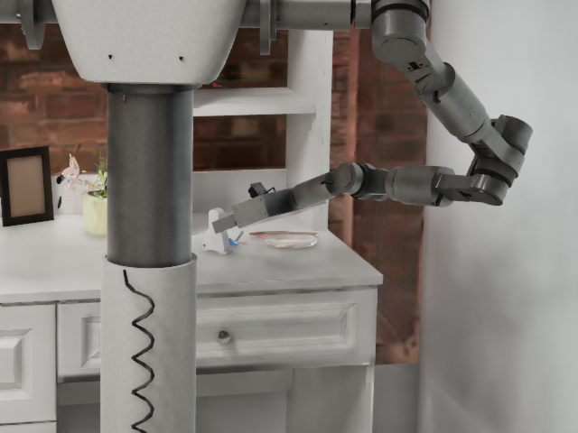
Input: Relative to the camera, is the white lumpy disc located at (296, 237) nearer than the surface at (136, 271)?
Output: no
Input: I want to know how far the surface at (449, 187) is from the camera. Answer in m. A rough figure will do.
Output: 3.5
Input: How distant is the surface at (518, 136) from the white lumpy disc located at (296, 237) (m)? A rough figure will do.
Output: 0.7
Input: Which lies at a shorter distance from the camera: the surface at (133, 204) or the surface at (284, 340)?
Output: surface at (133, 204)
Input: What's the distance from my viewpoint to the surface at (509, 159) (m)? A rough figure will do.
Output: 3.4
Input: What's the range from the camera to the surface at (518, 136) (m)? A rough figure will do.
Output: 3.4
